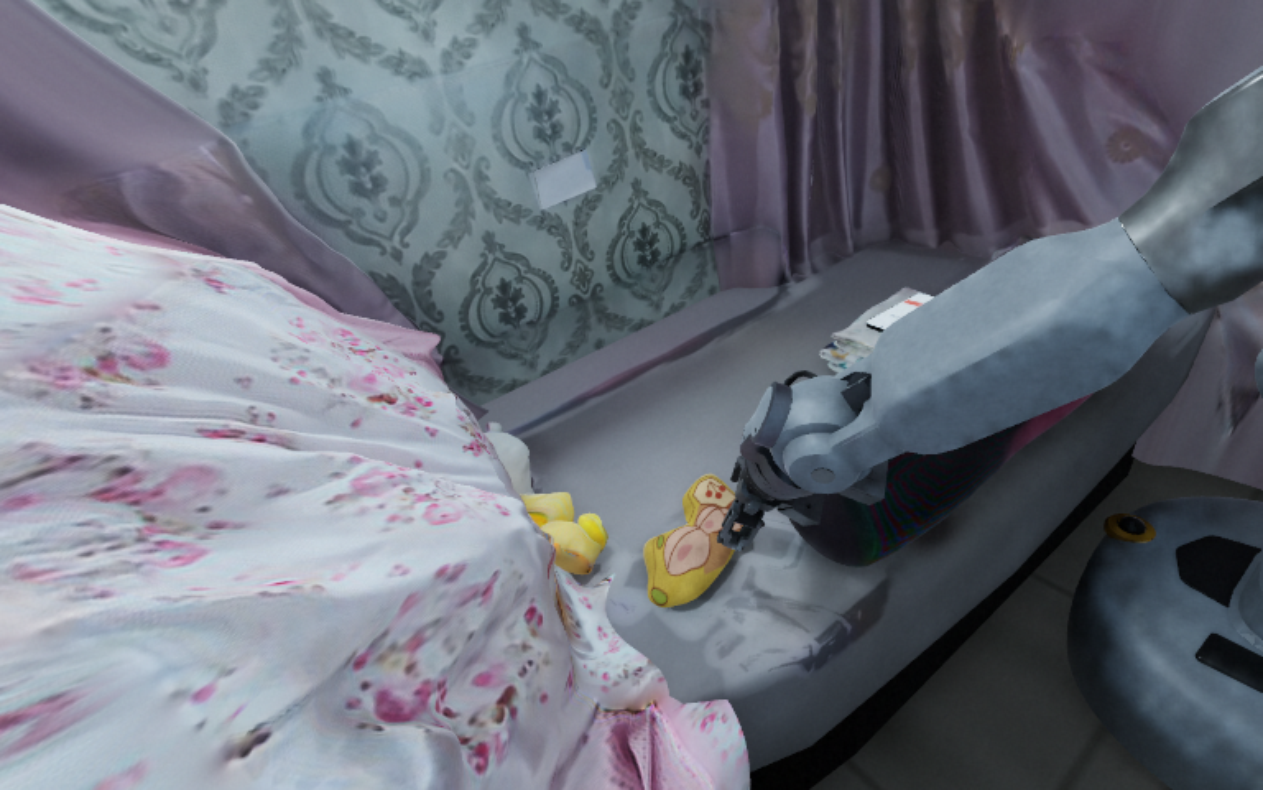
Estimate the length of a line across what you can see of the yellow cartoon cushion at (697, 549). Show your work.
Real size: about 8.9 cm
Edges: (673, 530), (722, 569)
Apparent size = sqrt((722 - 673)^2 + (569 - 530)^2) = 63 px
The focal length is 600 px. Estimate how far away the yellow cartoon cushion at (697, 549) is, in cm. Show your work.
Depth = focal length * real size / apparent size = 600 * 8.9 / 63 = 84.8 cm
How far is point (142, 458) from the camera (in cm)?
50.8
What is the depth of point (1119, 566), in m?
1.006
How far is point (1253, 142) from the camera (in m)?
0.290
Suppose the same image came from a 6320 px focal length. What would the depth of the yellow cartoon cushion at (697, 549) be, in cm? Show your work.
Depth = focal length * real size / apparent size = 6320 * 8.9 / 63 = 892.8 cm
